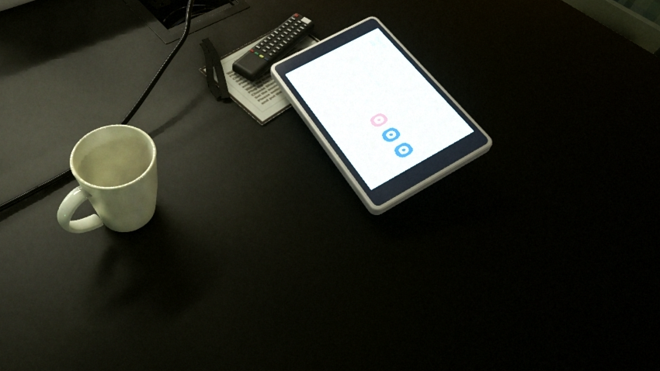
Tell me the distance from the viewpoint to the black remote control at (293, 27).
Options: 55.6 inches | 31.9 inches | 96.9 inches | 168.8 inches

31.9 inches

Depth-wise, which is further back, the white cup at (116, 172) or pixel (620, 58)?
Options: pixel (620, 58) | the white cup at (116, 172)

pixel (620, 58)

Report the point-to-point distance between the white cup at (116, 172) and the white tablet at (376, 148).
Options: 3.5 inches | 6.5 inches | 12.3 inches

12.3 inches

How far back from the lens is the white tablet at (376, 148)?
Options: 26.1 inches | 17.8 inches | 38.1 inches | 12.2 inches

26.1 inches

